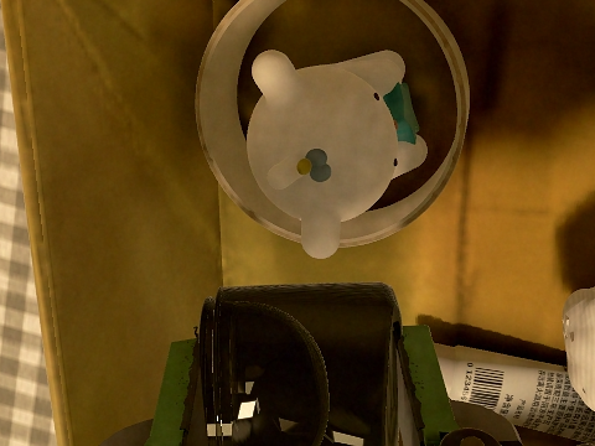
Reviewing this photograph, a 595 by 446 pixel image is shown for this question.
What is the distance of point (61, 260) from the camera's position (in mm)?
150

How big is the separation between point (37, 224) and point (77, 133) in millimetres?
24

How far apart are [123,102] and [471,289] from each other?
0.438 ft

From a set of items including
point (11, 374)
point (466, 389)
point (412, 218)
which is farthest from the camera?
point (11, 374)

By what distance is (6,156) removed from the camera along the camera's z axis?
11.37 inches

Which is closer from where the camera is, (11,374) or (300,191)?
(300,191)

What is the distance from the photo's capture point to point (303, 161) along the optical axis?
0.151 meters

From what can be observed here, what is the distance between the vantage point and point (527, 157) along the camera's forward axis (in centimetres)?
20.0

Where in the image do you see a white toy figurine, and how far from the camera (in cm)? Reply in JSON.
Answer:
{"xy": [320, 120], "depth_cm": 15.7}

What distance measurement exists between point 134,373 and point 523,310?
0.133 m

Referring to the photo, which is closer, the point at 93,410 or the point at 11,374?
the point at 93,410

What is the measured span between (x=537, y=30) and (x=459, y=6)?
25mm

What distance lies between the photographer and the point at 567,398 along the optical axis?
0.690 ft

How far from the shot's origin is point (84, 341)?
0.163m

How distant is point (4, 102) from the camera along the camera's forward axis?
0.927ft

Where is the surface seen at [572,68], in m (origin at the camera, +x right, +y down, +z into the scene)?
(0.084, -0.047, 0.188)

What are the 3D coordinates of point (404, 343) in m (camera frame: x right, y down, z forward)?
(0.025, 0.028, 0.145)

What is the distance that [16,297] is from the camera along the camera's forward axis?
1.000 feet
